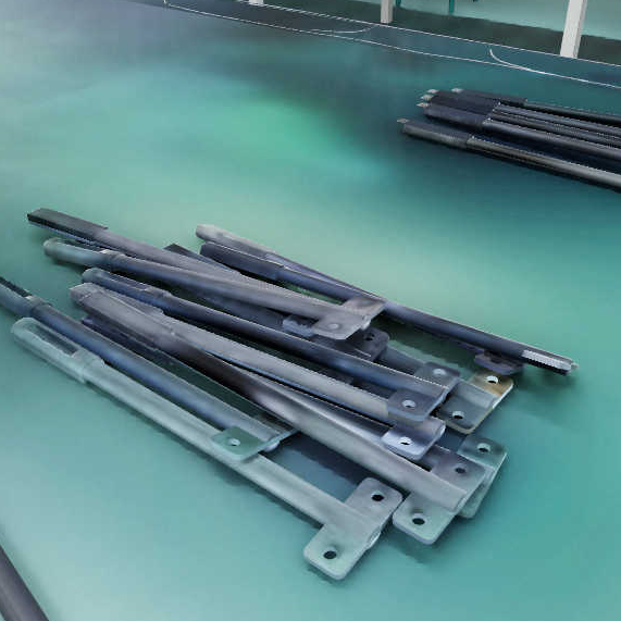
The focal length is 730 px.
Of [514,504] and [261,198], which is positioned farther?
[261,198]

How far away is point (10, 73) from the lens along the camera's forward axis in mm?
324

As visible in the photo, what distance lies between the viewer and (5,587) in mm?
105

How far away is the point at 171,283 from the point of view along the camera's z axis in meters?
0.167

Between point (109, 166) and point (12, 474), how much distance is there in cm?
13.4

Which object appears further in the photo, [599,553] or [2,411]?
[2,411]

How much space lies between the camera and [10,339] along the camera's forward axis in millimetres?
161

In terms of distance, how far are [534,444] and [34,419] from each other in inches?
3.70

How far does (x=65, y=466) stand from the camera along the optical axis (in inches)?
5.10

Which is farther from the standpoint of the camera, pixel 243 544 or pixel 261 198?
pixel 261 198

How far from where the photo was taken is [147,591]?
0.108m

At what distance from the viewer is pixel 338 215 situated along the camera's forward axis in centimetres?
20.6

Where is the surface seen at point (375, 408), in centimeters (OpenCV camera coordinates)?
(1.2, 1.8, 13.1)

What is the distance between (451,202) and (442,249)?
0.092 ft

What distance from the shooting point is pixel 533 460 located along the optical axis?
0.128 metres

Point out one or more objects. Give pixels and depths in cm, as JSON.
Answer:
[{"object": "rod", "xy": [429, 393], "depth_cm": 13.0}]

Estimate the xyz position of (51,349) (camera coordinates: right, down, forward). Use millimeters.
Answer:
(-53, 8, 151)

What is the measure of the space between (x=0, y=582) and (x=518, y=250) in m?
0.140
